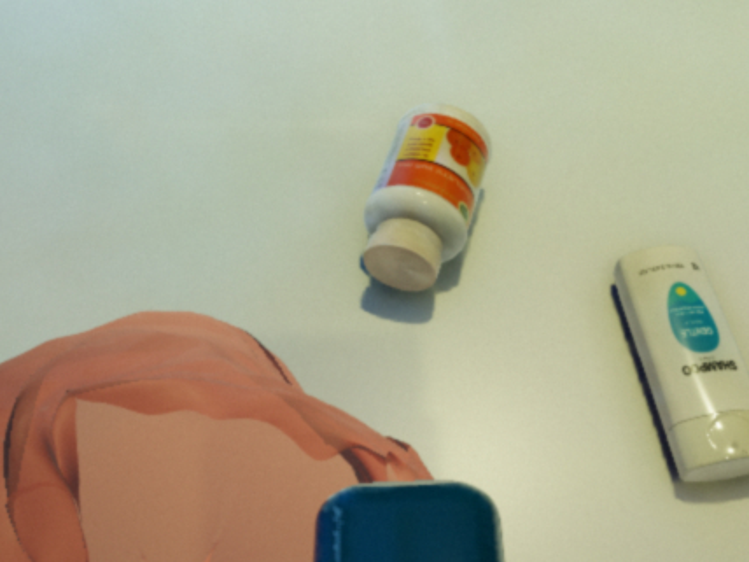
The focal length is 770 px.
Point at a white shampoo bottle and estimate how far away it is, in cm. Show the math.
Pixel: (711, 358)
Edge pixels: (638, 351), (727, 321)
Size in pixels = √((727 − 638)² + (351 − 321)²) = 94 px
Real size ≈ 4.6 cm
Depth = focal length × real size ÷ size in pixels = 770 × 4.6 ÷ 94 = 37.7 cm
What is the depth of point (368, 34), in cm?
53.6
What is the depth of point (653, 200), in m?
0.458
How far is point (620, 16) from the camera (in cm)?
54.9
